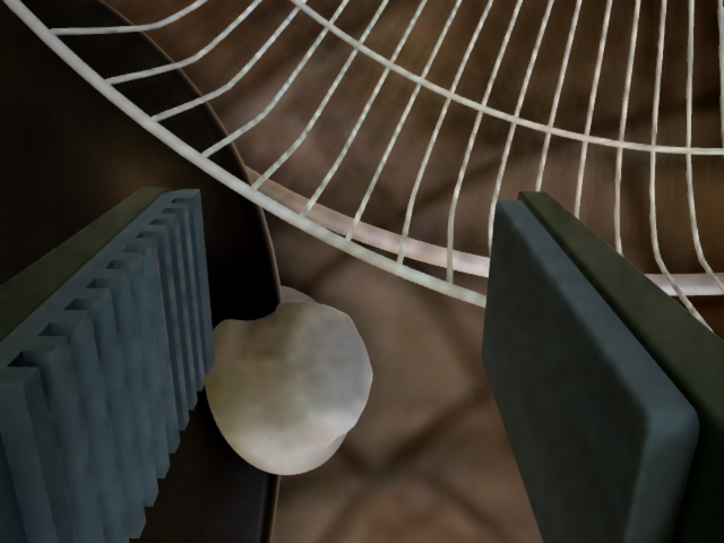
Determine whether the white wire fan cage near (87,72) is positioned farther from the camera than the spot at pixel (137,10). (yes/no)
No
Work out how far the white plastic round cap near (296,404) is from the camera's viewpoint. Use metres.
0.147 metres
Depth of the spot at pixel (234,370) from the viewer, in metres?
0.151 metres
